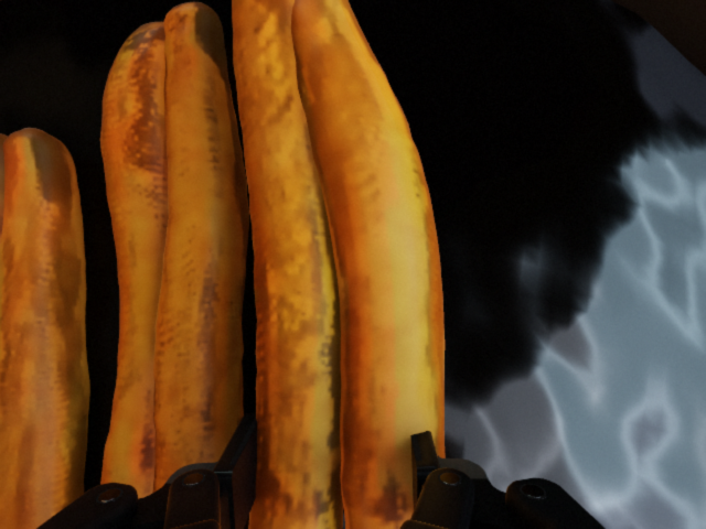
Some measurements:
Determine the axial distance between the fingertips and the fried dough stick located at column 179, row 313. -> 1.5 cm
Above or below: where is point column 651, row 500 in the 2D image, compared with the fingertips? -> below
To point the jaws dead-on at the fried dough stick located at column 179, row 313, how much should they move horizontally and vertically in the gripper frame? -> 6.3 cm left and 4.0 cm up
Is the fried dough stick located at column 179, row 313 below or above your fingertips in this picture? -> above
